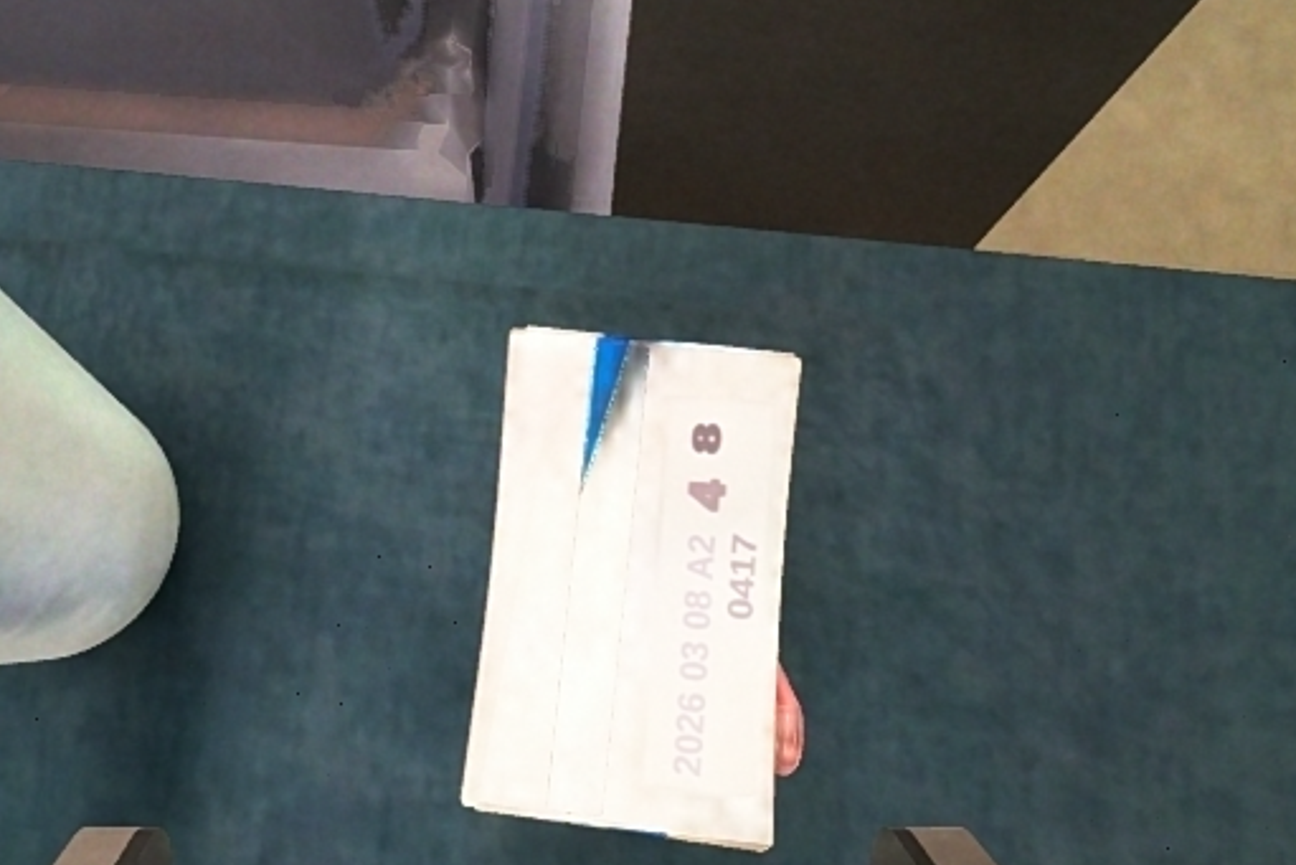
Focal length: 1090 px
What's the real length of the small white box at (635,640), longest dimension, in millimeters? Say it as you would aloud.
Sixty-three millimetres.

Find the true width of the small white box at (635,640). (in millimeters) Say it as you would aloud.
Thirty-seven millimetres.

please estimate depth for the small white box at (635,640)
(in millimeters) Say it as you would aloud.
One hundred thirty-nine millimetres.

